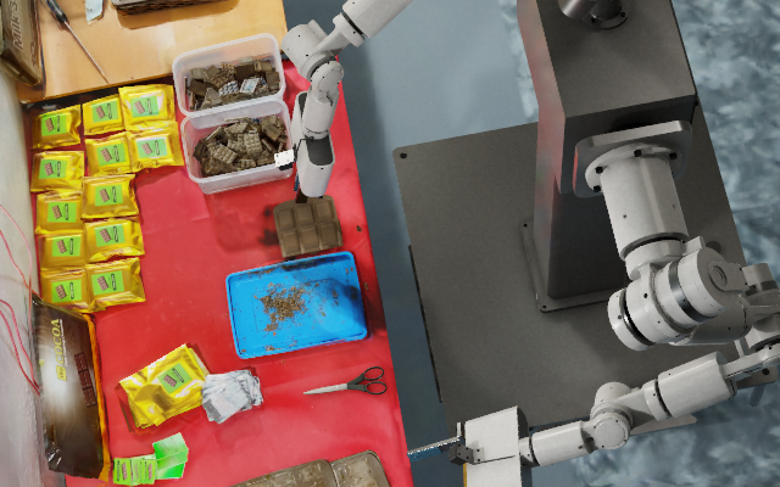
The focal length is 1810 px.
What size is the large brown chocolate pack located at (63,368) along its longest edge? -> It's 1.0 feet long.
width check, the gold pouch located at (109,202) vs 0.21 feet: is it wider
Yes or no? -> Yes.
Planning a pinch grasp on the blue tray located at (326,313): how wide is it? -> About 0.8 feet across.
